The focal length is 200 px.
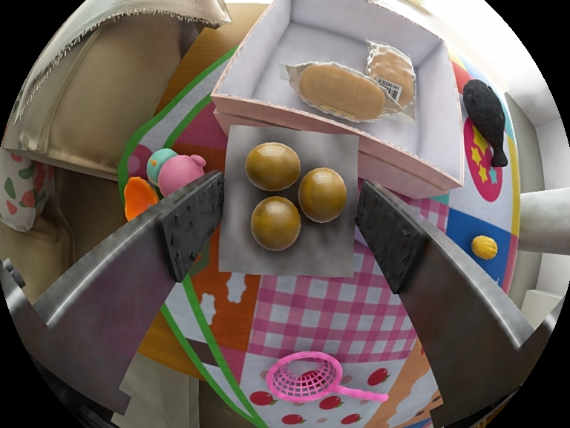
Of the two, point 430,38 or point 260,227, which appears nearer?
point 260,227

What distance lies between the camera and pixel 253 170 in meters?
0.080

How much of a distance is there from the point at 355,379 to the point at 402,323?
0.274ft

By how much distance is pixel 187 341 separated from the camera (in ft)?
0.529

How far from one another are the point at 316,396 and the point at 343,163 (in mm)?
211

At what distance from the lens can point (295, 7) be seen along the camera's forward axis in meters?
0.148

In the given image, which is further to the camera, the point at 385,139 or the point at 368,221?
the point at 385,139

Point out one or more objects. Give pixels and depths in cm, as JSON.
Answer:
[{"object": "yellow toy corn cob", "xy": [481, 247], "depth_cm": 15.5}, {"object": "wrapped brown bun", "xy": [326, 82], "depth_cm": 12.5}, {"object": "dark grey plush toy", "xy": [482, 108], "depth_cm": 14.8}, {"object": "pink toy scoop net", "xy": [338, 390], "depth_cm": 14.0}]

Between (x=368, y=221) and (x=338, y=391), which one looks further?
(x=338, y=391)

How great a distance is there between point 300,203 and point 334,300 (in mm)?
123

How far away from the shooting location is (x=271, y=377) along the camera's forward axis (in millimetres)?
139

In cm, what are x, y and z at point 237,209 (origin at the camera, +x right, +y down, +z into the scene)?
(-2.3, -0.2, 9.5)

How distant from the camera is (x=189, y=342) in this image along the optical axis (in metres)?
0.161

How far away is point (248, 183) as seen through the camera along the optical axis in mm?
95

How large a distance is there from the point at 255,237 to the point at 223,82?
10.0cm

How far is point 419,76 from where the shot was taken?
0.575 ft

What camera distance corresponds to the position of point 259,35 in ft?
0.391

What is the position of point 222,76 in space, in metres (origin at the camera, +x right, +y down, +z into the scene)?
(-0.040, -0.087, 0.104)
